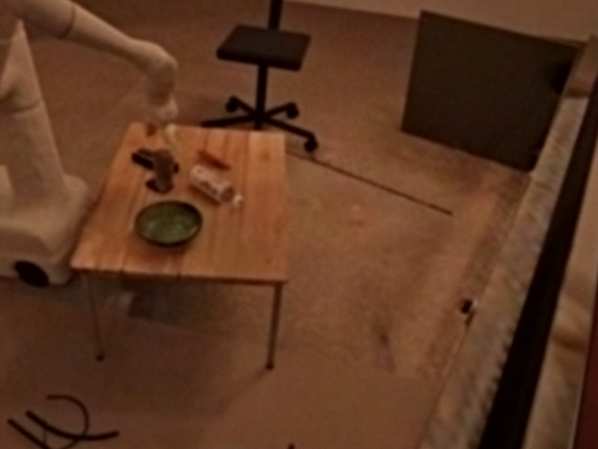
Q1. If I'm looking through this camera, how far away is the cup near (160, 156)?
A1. 157 cm

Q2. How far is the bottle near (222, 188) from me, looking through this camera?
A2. 155 cm

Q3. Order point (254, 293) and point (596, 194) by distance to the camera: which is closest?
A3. Point (596, 194)

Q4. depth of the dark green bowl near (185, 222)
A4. 148 cm

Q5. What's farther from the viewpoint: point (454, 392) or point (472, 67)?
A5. Point (472, 67)

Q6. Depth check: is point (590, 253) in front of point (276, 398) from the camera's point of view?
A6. Yes

